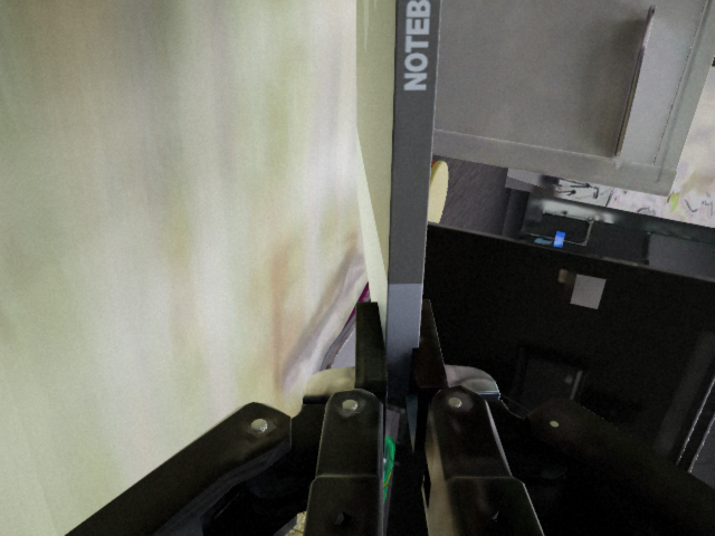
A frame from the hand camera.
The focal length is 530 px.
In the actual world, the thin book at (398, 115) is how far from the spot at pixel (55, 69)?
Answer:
0.158m
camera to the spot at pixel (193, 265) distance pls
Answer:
0.301m
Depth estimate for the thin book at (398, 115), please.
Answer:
0.102m
